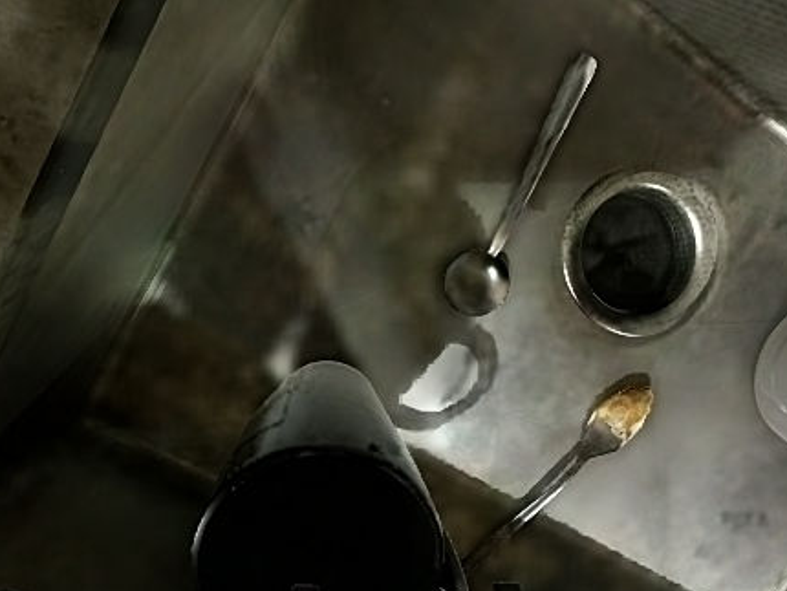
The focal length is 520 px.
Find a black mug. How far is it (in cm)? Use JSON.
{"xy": [319, 465], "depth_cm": 31.4}
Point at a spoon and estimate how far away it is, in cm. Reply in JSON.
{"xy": [482, 275], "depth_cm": 32.6}
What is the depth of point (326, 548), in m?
0.248
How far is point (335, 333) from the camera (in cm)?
32.8
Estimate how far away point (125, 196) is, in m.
0.218
